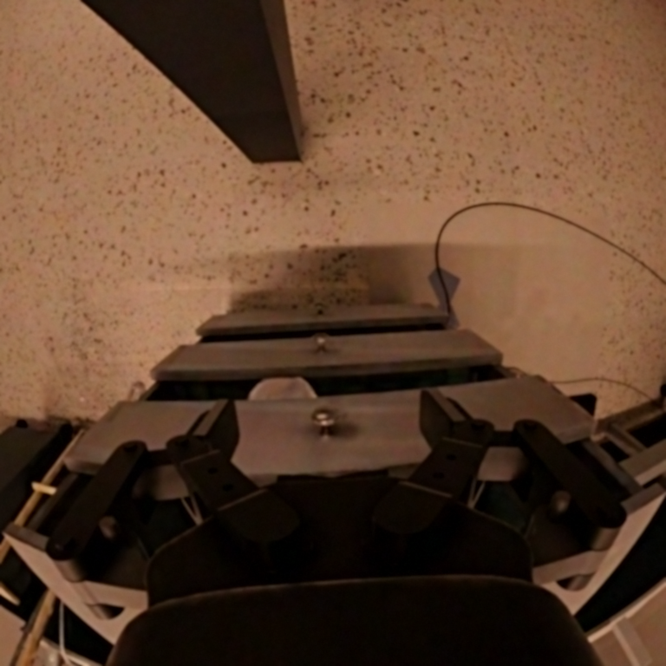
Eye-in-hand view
The gap from the gripper tips to the spot at (165,26) is around 36 centimetres.
In the wrist camera view, aligning the jaws with the spot at (361,468) takes a move of 3 centimetres to the right and 9 centimetres down.
The gap between the jaw tips and the spot at (629,479) is about 30 centimetres.
Measured from the camera, the spot at (361,468) is 25 centimetres away.
